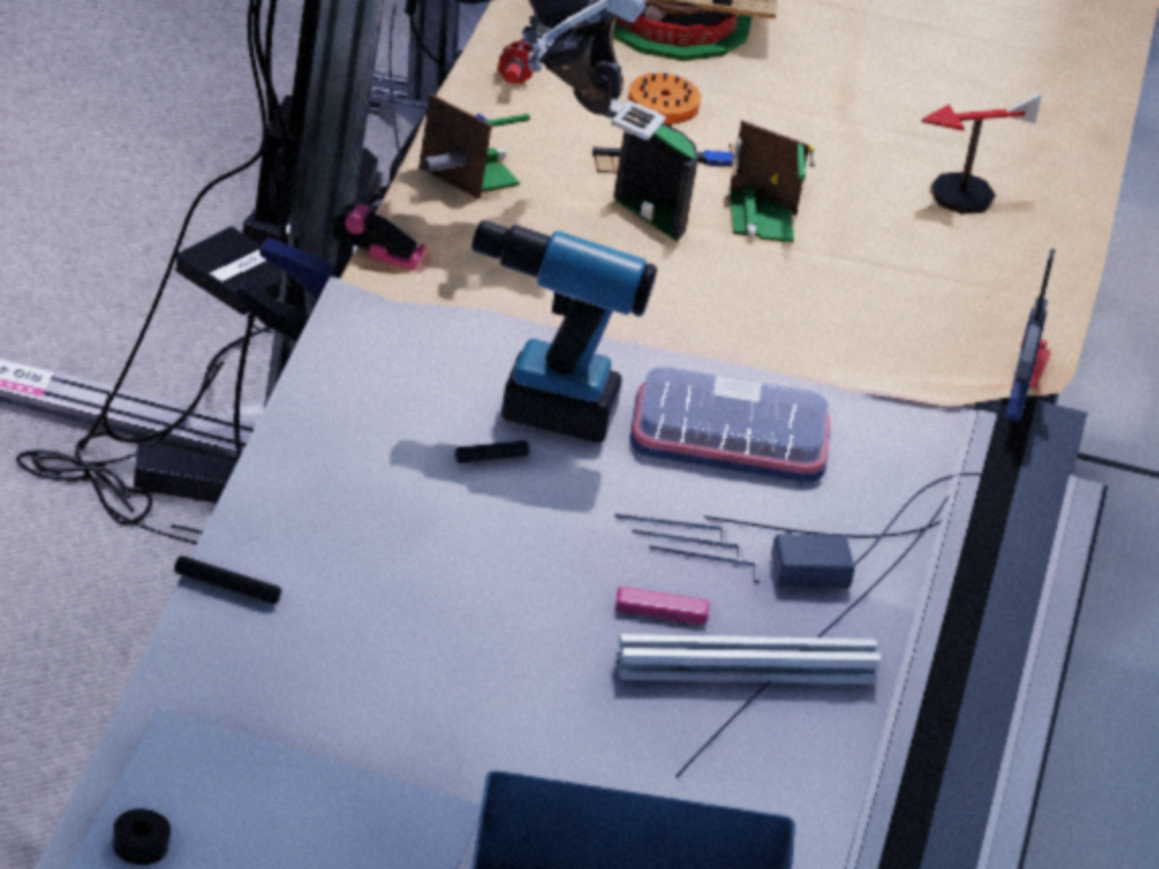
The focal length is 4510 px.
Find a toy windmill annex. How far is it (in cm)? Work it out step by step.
Pixel: (766, 202)
Opposite edges: (759, 237), (779, 134)
Apparent span = sqrt((779 - 759)^2 + (237 - 134)^2) = 105 px
True span ≈ 10.7 cm
Depth = focal length * true span / apparent span = 4510 * 10.7 / 105 = 459.6 cm
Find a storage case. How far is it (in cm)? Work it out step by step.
Pixel: (687, 405)
Opposite edges: (633, 407), (829, 440)
Apparent span = sqrt((829 - 633)^2 + (440 - 407)^2) = 199 px
True span ≈ 19.1 cm
Depth = focal length * true span / apparent span = 4510 * 19.1 / 199 = 432.9 cm
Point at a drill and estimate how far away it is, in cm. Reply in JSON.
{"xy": [577, 409], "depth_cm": 427.7}
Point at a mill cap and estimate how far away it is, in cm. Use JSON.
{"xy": [668, 189], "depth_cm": 461.4}
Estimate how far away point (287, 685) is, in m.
3.97
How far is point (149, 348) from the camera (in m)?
5.50
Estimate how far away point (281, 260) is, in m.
4.54
